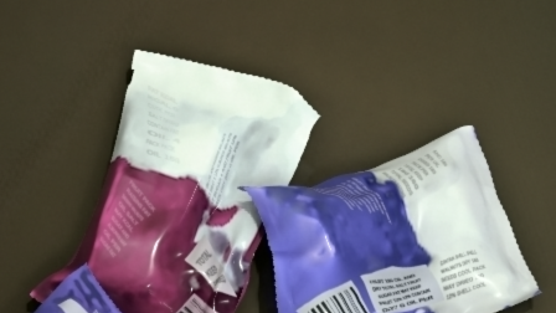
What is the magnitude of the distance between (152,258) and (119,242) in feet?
0.043

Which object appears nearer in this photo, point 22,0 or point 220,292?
point 220,292

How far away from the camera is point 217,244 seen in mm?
931

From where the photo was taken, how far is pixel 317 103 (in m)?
0.973

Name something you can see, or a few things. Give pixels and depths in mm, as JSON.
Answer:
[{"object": "snack pack", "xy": [365, 250], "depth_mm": 920}]

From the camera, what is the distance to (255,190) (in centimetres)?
92.1

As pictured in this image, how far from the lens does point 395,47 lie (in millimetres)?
985

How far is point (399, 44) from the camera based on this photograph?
0.985m

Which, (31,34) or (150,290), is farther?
(31,34)

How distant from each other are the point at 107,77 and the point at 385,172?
115 millimetres

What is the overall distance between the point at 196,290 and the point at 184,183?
0.039 m

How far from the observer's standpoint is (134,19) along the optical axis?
3.233ft

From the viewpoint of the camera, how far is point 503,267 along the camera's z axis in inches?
36.70

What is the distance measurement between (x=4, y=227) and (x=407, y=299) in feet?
0.502

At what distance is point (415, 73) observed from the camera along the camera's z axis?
0.980 metres

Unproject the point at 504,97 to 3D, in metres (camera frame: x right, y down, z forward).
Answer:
(0.087, -0.023, 0.977)

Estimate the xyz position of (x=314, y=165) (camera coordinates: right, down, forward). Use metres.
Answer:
(0.014, 0.004, 0.962)

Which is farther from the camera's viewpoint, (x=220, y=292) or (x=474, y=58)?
(x=474, y=58)
